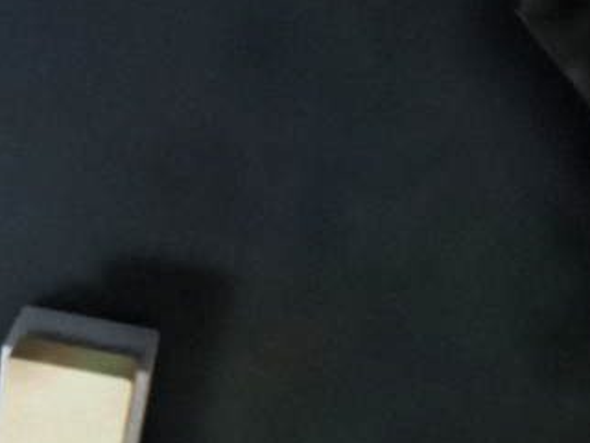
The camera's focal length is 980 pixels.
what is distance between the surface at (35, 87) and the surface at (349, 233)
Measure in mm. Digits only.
76
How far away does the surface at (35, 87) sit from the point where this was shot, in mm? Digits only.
212
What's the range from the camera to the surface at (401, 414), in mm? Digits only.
243
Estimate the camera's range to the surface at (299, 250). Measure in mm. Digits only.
227
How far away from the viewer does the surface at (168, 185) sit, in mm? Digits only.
221
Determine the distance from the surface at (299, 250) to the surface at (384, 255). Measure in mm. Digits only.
20
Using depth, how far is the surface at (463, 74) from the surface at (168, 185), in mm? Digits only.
69
